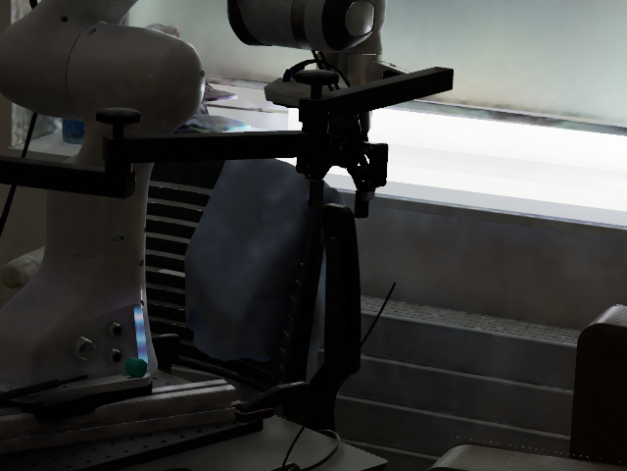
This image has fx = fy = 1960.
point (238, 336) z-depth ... 2.76 meters
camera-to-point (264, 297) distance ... 2.75 meters
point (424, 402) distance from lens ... 3.18 meters
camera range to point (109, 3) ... 2.14 meters
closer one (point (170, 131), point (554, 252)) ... point (170, 131)
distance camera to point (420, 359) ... 3.17 meters
